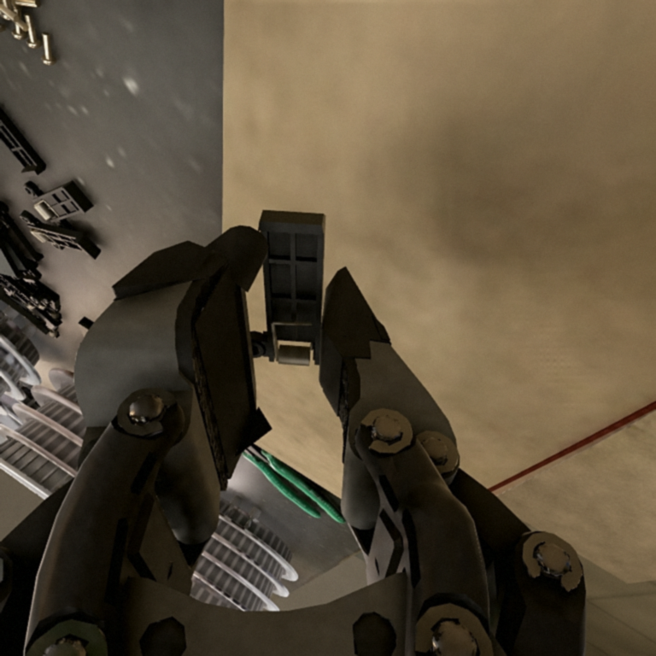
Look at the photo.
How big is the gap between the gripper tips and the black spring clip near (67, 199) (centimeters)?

18.0 centimeters.

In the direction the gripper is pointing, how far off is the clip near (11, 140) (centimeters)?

13.7 centimeters.

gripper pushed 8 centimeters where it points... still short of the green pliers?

Yep.

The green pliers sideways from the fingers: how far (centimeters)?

Left by 2.7 centimeters.

